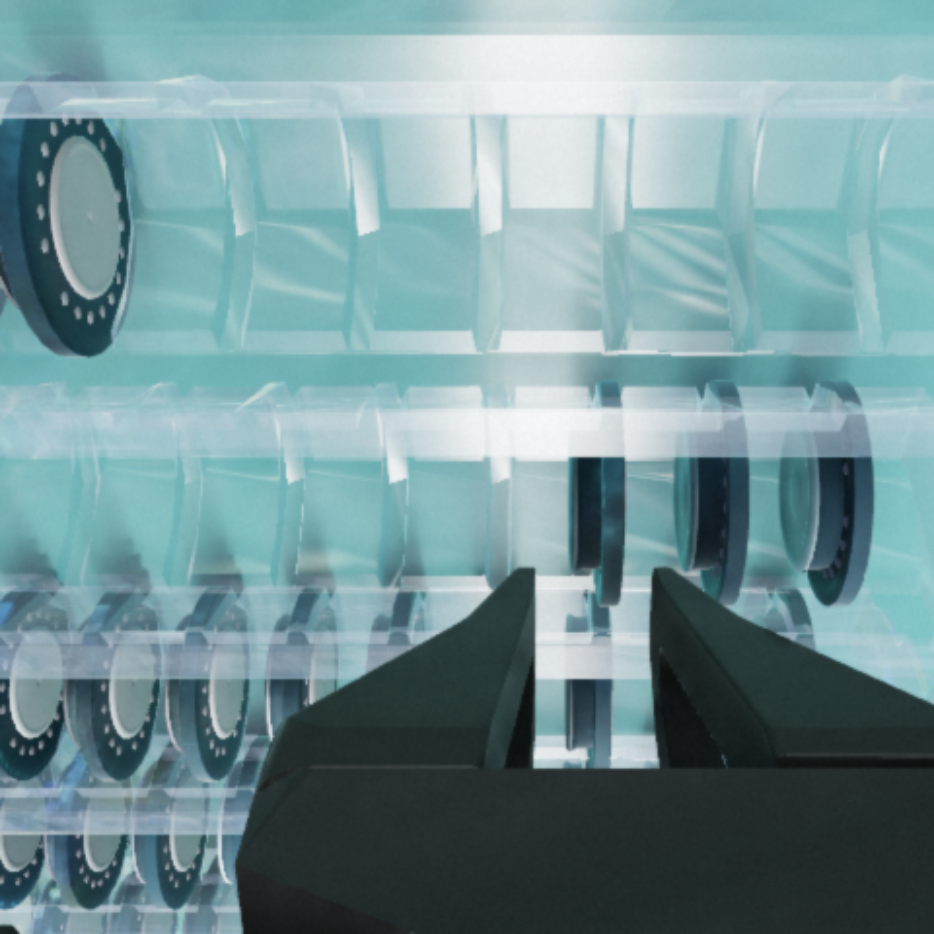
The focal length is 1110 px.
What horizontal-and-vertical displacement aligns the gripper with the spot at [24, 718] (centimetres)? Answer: 11.3 centimeters to the left, 5.0 centimeters down
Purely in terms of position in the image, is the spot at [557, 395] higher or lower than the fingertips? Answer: higher
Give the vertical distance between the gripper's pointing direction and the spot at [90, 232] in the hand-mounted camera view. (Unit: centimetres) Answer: 5.5 centimeters up
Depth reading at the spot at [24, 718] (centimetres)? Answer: 22.5 centimeters
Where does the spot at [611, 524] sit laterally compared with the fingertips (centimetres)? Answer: 0.3 centimeters to the right
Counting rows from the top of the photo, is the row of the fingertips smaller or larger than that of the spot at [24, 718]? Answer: smaller
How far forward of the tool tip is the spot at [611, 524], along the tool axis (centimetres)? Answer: 0.8 centimeters
